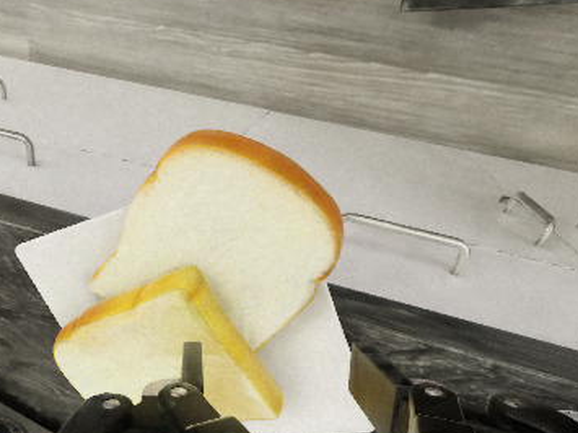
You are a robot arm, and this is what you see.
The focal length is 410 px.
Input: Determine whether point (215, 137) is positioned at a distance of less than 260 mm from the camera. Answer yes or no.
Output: Yes
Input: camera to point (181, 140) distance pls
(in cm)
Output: 18.3 cm
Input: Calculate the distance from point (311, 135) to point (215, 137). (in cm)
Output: 62.5 cm
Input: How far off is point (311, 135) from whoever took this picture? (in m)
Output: 0.796 m
